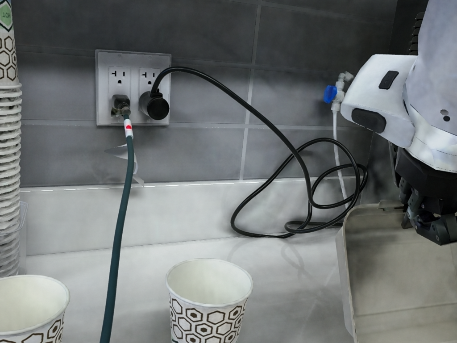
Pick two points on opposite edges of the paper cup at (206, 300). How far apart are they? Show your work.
Physical span ≈ 7.5 cm
Endpoints: (169, 300), (247, 300)
Span in the image = 247 - 169 = 78 px
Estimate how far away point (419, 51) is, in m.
0.284
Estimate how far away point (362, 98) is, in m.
0.353
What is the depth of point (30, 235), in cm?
66.6
